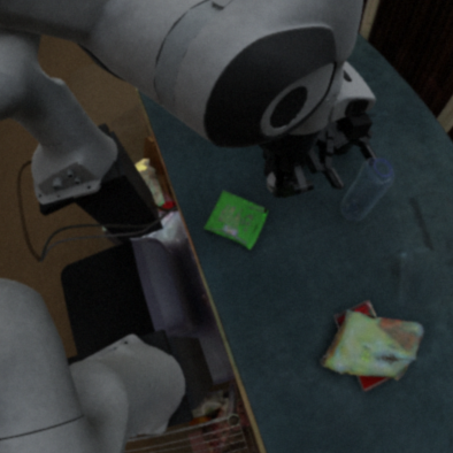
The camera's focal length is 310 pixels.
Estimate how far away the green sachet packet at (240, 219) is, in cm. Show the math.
True size ≈ 10.0 cm
Opposite edges: (214, 208), (261, 229)
Size in pixels = √((261 - 214)² + (229 - 208)²) = 51 px
Distance from the camera = focal length · true size / size in pixels = 310 · 10.0 / 51 = 60.8 cm
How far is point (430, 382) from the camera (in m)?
0.423
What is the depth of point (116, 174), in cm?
63.8
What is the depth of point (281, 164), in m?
0.354
